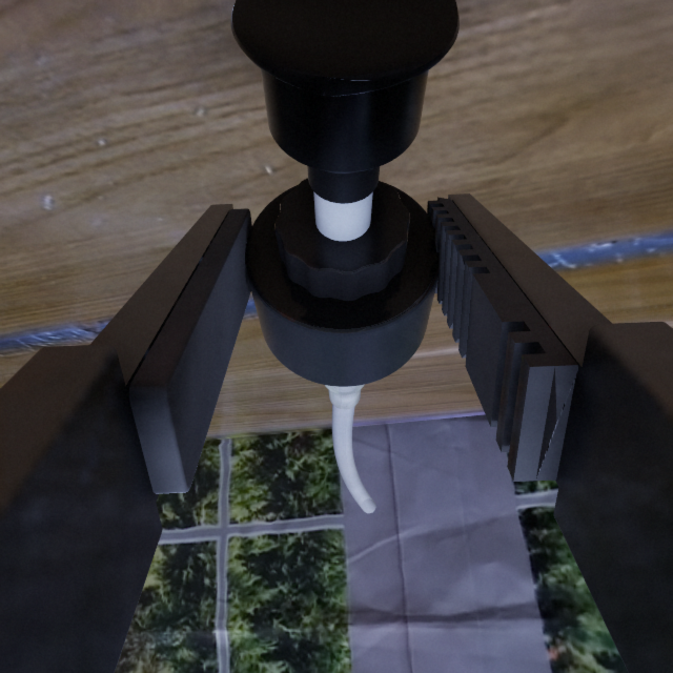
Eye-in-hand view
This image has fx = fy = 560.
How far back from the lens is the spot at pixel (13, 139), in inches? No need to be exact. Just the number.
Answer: 7
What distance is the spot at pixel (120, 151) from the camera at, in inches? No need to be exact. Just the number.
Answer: 7
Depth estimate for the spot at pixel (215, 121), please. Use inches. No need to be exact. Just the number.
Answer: 7
